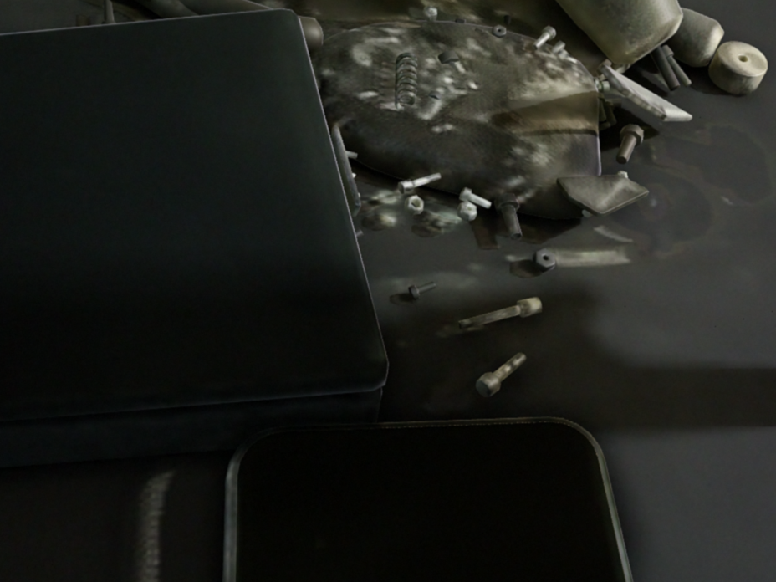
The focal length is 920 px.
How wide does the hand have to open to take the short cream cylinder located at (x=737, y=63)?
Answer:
1.7 cm.
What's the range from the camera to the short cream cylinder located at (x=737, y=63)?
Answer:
29.8 cm.
